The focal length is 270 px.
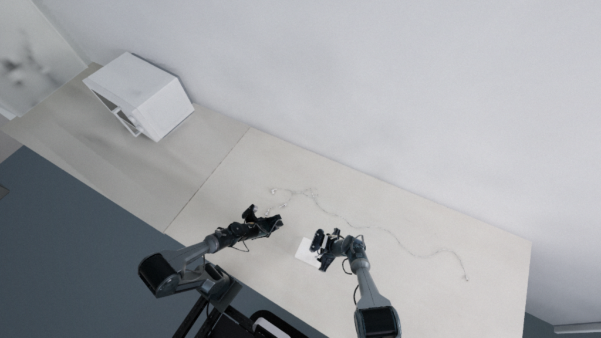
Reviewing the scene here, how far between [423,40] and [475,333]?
0.98 m

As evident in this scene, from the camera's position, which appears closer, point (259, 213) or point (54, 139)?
point (259, 213)

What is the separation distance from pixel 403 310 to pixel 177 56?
4.932ft

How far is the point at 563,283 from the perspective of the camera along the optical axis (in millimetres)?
1213

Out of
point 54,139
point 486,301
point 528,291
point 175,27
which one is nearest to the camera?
point 486,301

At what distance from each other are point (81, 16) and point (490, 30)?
1.96 meters

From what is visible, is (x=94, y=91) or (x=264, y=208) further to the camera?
(x=94, y=91)

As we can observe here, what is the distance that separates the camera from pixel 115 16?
135.6 cm

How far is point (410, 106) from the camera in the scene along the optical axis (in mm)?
890

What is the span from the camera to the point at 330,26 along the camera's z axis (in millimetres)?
810

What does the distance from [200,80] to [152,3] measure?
0.38 m

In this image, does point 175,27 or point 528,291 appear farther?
point 528,291

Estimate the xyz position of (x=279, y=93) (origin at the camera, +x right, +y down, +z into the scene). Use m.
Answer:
(-0.090, -0.327, 1.177)

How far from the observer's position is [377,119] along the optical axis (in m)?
1.01

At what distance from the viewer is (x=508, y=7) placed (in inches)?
22.52

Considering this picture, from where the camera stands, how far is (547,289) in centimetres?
131.4

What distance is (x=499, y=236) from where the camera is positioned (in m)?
1.12

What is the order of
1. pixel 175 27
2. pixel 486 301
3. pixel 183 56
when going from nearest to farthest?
pixel 486 301, pixel 175 27, pixel 183 56

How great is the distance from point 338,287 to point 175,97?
1229 mm

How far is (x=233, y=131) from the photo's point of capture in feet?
5.00

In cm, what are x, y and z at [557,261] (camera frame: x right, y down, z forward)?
(105.2, 37.8, 111.9)

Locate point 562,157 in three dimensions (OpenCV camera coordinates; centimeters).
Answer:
(73.4, -3.2, 76.6)

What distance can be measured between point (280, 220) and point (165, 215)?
58.3 centimetres
